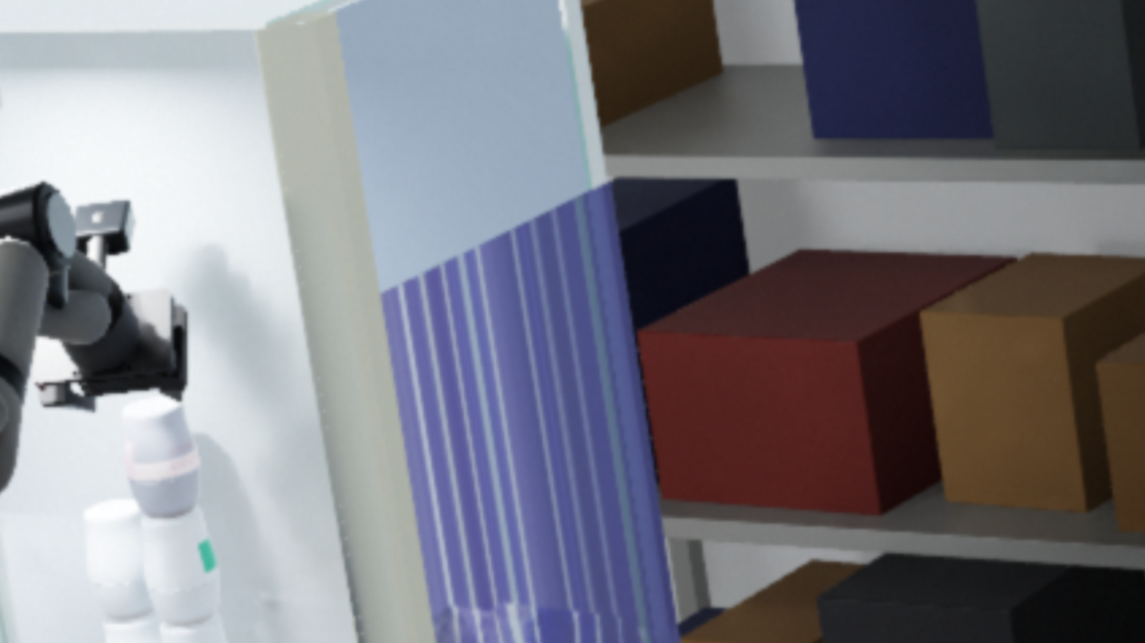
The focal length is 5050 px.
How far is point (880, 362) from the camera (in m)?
5.51
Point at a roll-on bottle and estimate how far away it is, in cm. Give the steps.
Location: (147, 440)
Edge pixels: (149, 398), (165, 479)
Size in pixels = sqrt((165 - 149)^2 + (479 - 398)^2) = 83 px
True size ≈ 6.4 cm
Distance from the camera = focal length * true size / size in pixels = 5050 * 6.4 / 83 = 389.4 cm
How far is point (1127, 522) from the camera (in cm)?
532.5
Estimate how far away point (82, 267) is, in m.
3.55
